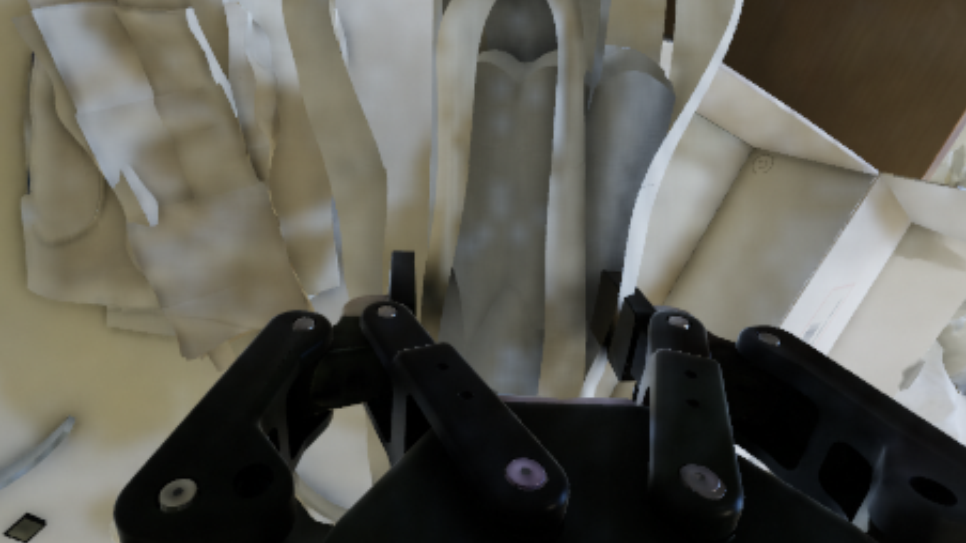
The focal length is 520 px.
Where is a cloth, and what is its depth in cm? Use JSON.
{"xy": [509, 56], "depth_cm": 16.3}
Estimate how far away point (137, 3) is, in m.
0.343
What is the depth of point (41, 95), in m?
0.366
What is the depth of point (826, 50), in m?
0.805
